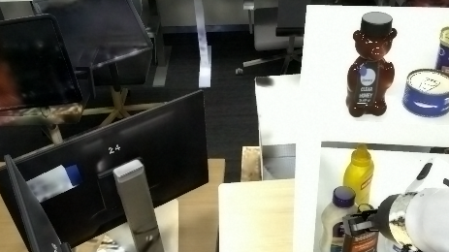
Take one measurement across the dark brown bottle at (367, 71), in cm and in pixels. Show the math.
Real size ≈ 6.2 cm
Edges: (348, 70), (394, 73)
Size in pixels = √((394 − 348)² + (73 − 70)²) = 46 px
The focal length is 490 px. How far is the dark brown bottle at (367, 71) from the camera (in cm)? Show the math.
Distance from the camera = focal length × real size / size in pixels = 490 × 6.2 / 46 = 66.0 cm
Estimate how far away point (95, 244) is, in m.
1.411
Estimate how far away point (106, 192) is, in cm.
120.1
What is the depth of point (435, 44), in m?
0.844
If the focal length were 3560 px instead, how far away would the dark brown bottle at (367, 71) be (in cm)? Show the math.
Distance from the camera = focal length × real size / size in pixels = 3560 × 6.2 / 46 = 479.8 cm
